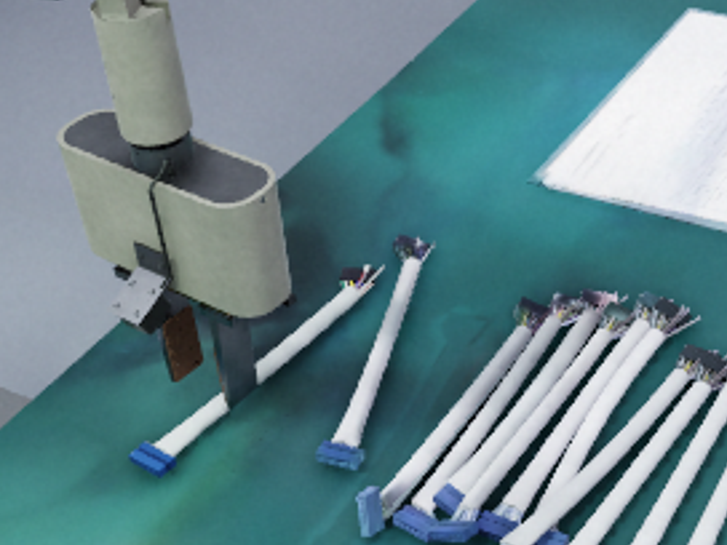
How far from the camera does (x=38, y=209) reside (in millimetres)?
2649

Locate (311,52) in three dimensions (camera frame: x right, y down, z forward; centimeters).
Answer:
(-9.2, -39.8, 296.9)

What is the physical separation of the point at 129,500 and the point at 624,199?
0.446m

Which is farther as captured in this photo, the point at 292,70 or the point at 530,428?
the point at 292,70

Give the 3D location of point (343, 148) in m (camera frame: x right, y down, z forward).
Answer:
(-0.016, -0.101, 1.336)

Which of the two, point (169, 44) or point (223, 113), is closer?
point (169, 44)

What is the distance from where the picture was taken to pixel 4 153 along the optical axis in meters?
2.794

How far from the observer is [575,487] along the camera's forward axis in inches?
38.44

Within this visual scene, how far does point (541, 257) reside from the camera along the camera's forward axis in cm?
119.1

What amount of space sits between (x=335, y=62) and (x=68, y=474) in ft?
6.367

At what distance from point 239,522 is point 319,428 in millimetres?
92

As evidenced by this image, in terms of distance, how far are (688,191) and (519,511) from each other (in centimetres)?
36.4

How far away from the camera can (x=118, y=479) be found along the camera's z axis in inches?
41.43

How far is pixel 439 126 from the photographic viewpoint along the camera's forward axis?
1347mm

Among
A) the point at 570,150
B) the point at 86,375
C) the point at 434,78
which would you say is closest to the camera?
the point at 86,375

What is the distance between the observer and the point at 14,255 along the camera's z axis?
255.6 centimetres

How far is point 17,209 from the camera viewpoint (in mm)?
2655
